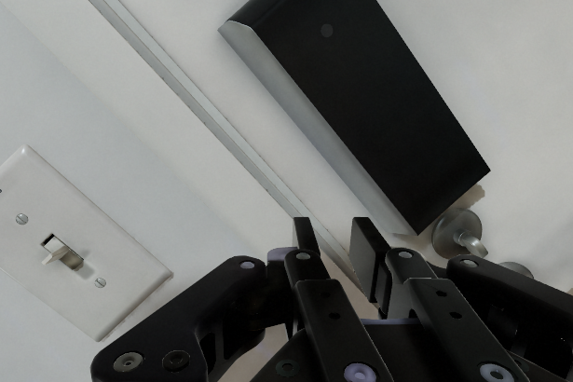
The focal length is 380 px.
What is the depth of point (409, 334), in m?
0.091
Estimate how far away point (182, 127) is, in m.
0.220
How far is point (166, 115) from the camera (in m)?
0.217
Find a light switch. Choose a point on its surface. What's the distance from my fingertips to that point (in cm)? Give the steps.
Where the fingertips would meet: at (328, 236), depth: about 17.0 cm
Light switch: at (27, 209), depth: about 22.2 cm
Forward = object depth - fingertip depth = 22.2 - 17.0 = 5.2 cm
Right of the fingertips: about -17.0 cm
Down from the fingertips: about -1.3 cm
Distance = sqrt(forward^2 + right^2 + down^2) = sqrt(5.2^2 + (-17.0)^2 + (-1.3)^2) = 17.8 cm
